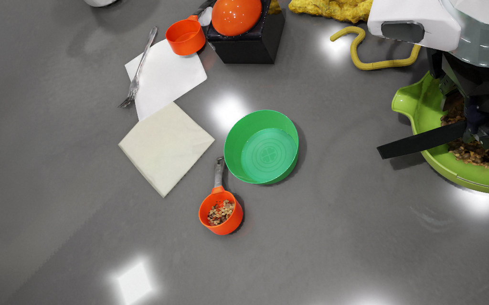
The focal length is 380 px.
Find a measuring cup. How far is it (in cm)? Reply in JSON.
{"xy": [181, 44], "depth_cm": 70.6}
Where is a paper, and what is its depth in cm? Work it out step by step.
Position in the image: (159, 135)
Opposite edges: (139, 172), (189, 117)
Size in the image = sqrt((189 - 139)**2 + (172 - 117)**2) = 74 px
True size ~ 13.7 cm
Depth = focal length * true size / size in the image = 380 * 13.7 / 74 = 70.4 cm
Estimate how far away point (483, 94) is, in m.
0.314
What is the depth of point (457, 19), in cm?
24.1
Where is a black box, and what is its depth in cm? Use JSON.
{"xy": [250, 35], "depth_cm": 61.1}
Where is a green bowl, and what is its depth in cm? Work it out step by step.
Position in the image: (271, 148)
Opposite edges: (224, 147), (298, 147)
Size in the image = 298 - 224 = 74 px
True size ~ 11.7 cm
Depth = focal length * true size / size in the image = 380 * 11.7 / 74 = 60.1 cm
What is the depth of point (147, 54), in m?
0.796
